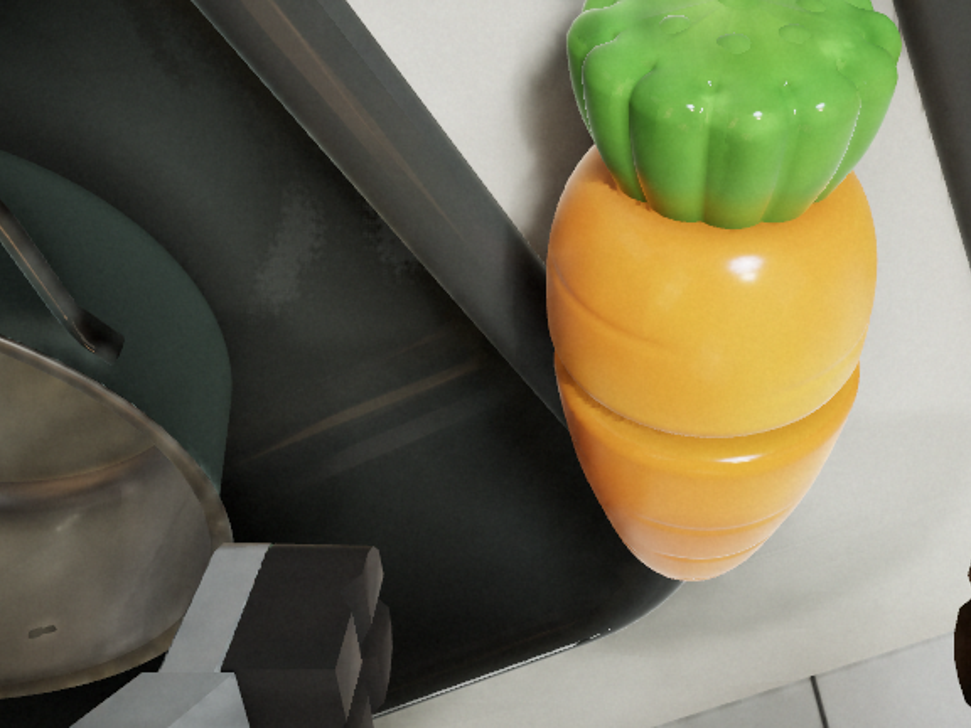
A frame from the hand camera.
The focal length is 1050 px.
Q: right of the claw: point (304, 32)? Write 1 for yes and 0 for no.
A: 0
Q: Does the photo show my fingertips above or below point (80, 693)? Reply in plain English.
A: In the photo, the fingertips are above point (80, 693).
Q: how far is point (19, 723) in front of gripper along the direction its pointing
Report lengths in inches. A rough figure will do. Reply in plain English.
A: Point (19, 723) is 3 in ahead.
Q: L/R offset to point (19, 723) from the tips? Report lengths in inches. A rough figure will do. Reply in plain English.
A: Best guess: 6 in to the left.
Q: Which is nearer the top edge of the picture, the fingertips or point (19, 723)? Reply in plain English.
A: The fingertips are nearer the top of the picture than point (19, 723).
